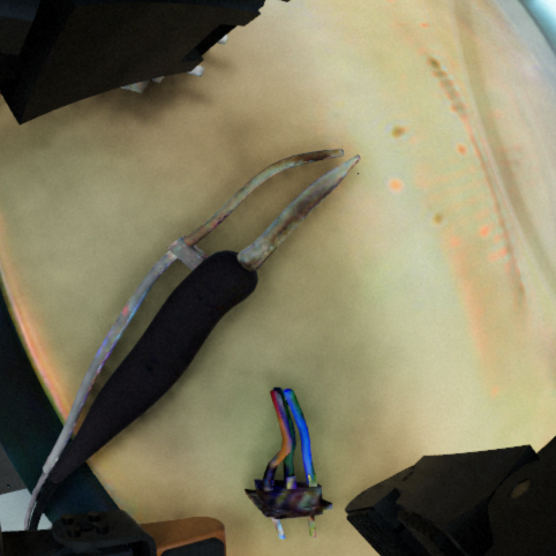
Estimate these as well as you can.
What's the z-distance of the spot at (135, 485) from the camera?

Around 4.6 in

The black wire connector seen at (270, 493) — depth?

Around 4.3 in

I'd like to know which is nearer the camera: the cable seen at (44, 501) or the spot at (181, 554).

The spot at (181, 554)

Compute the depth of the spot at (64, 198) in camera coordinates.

Around 4.7 in

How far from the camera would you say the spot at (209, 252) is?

Around 4.8 in

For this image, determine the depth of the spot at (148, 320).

Around 4.7 in

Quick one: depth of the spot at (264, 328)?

Around 4.9 in

